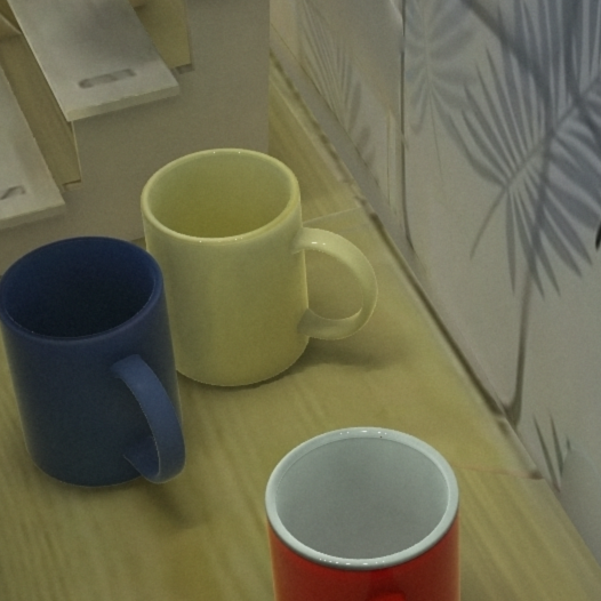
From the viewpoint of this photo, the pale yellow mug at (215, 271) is 90 cm away.
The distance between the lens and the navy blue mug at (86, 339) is 83 cm.
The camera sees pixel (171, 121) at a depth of 101 cm.
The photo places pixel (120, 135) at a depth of 100 cm.
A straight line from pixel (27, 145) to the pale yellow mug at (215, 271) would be 20 cm long.
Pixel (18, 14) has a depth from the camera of 104 cm.
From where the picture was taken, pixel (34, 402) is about 87 cm away.
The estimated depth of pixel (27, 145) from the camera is 104 cm.
